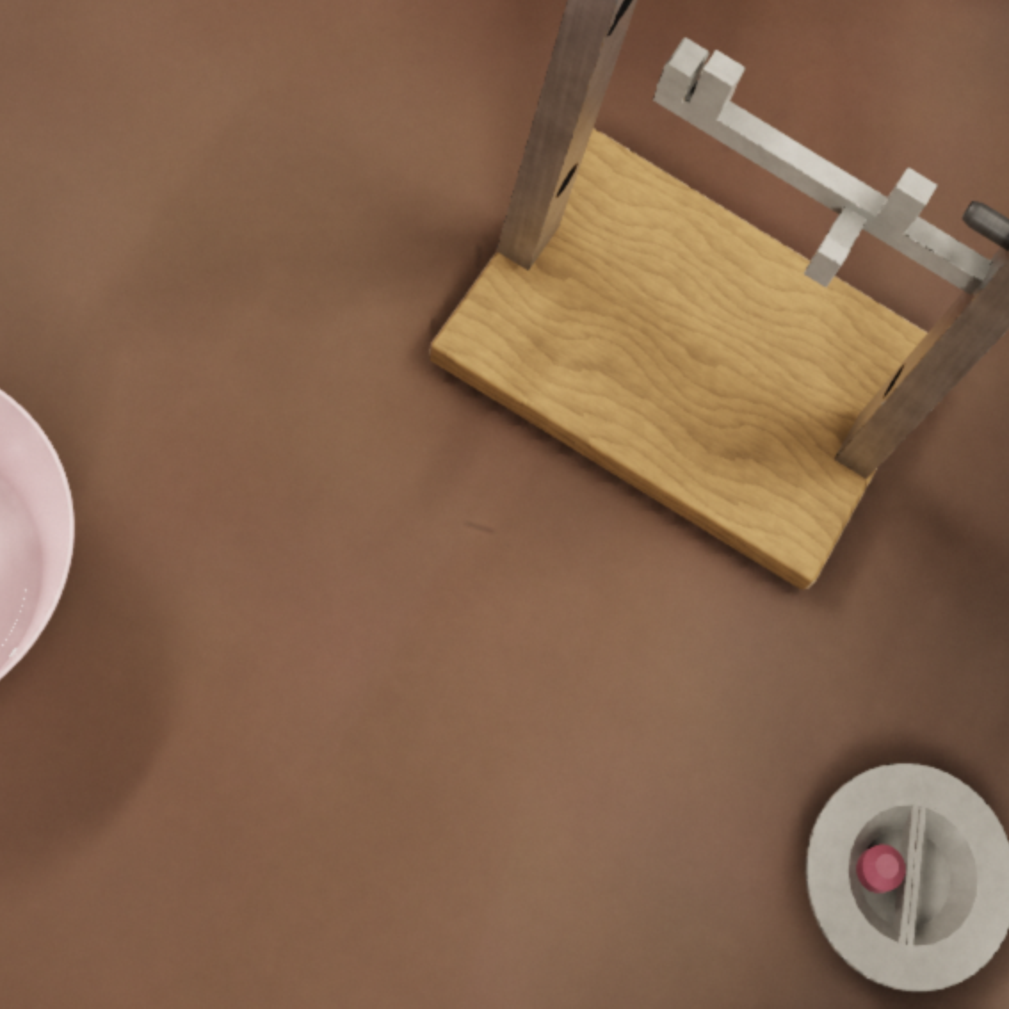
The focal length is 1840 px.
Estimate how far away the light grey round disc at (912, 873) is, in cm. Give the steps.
True size ≈ 7.4 cm
Edge pixels: (912, 763), (912, 990)
Size in the image = 990 - 763 = 227 px
Distance from the camera = focal length · true size / size in the image = 1840 · 7.4 / 227 = 60.0 cm
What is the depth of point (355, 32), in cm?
71.1
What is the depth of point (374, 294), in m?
0.670
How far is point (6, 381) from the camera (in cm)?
62.8
